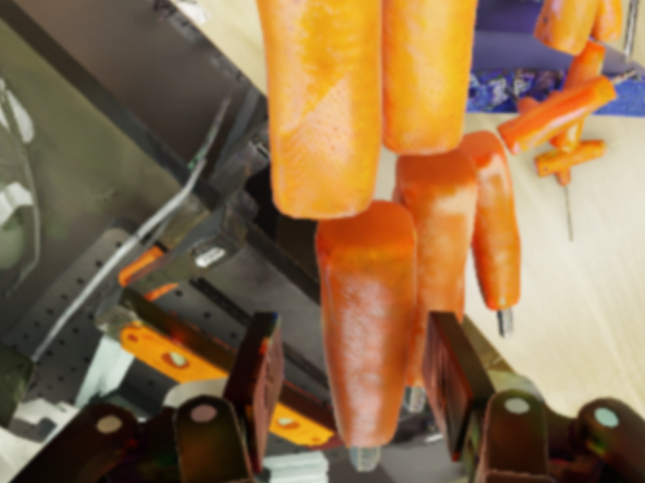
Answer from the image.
Estimate the camera's range to the orange spirit level located at 150,326. Use centimeters.
29.3 cm
From the camera, how far is pixel 129,344? Use centimeters.
30.4 cm
I want to know how far pixel 16,464 is from the camera. Use centimeters.
21.3 cm
I want to know how far pixel 354,66 is from the camera. Use centimeters.
7.8 cm
How far away from the viewer does pixel 286,390 sit? Use centimeters.
35.9 cm
